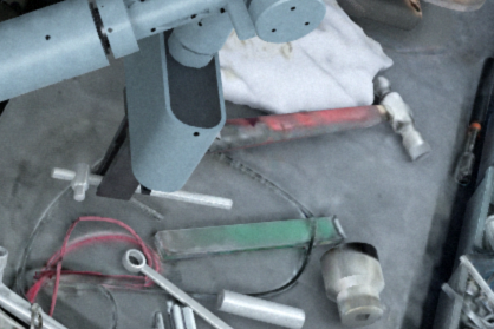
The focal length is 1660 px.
the large grey socket at [344, 271] grasp width: 5 cm
physical length of the large grey socket at [344, 271]: 8 cm
